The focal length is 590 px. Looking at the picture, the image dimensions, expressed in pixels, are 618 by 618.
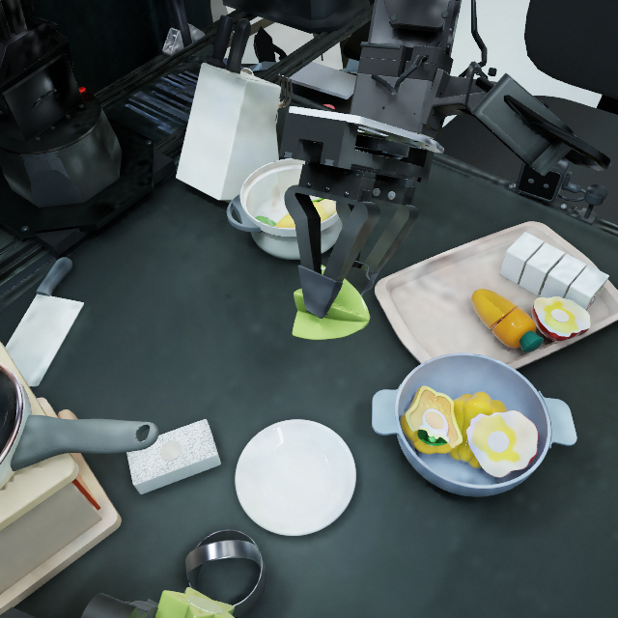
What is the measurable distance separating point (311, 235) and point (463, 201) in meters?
0.41

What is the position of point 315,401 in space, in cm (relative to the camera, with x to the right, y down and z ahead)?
(0.6, 8.5, 54.1)

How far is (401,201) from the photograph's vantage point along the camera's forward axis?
38.4 cm

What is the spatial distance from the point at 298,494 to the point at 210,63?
473mm

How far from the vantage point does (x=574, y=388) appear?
0.54 m

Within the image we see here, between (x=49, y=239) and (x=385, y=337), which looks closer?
(x=385, y=337)

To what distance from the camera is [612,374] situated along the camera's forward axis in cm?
54.3

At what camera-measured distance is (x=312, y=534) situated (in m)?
0.47

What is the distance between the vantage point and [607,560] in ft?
1.46

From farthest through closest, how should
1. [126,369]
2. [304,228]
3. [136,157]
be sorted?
[136,157] → [126,369] → [304,228]

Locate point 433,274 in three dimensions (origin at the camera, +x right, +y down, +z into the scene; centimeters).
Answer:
(13.2, -3.7, 62.6)

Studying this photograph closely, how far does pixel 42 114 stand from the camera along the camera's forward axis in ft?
2.08

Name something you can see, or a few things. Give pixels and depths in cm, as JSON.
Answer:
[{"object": "frying pan", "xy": [39, 430], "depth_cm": 37.2}, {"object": "toy cleaver", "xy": [42, 326], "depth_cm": 60.3}, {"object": "white round plate", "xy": [293, 456], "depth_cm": 50.5}]

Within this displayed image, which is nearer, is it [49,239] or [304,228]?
[304,228]

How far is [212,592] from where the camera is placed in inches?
17.44

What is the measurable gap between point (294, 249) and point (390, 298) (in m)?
0.12

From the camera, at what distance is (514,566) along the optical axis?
17.49 inches

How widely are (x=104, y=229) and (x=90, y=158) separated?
0.277 ft
